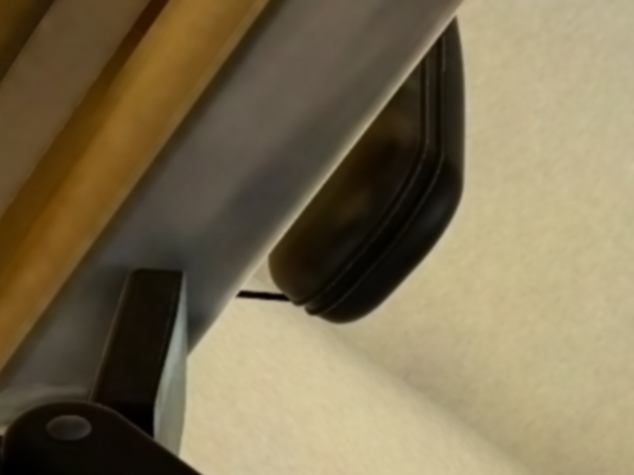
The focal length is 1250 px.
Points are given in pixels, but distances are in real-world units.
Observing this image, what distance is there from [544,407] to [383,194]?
72.6 cm

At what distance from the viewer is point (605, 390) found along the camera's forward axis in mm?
1009

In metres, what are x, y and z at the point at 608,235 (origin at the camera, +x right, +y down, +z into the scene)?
(0.222, -0.002, 0.961)

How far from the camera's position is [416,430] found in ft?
3.07

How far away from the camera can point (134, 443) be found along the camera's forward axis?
11.2cm

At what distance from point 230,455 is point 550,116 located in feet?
1.22

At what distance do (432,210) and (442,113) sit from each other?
0.143 feet

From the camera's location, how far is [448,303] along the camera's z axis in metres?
0.98

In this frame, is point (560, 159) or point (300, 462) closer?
point (300, 462)

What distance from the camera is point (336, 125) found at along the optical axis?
15.1 cm

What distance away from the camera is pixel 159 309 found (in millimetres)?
143

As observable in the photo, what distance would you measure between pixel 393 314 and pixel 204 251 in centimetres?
83.1

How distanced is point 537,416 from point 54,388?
0.92 metres

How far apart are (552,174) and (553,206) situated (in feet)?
0.08

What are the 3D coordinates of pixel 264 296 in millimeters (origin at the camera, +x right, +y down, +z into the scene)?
(-15, 17, 357)

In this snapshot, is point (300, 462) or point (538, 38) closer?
point (300, 462)

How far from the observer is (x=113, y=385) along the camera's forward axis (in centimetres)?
12.6

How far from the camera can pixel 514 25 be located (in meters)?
0.90

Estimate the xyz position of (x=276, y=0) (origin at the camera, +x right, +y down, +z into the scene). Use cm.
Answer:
(-0.5, -2.8, 14.6)

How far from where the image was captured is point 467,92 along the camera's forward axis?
91.9 centimetres
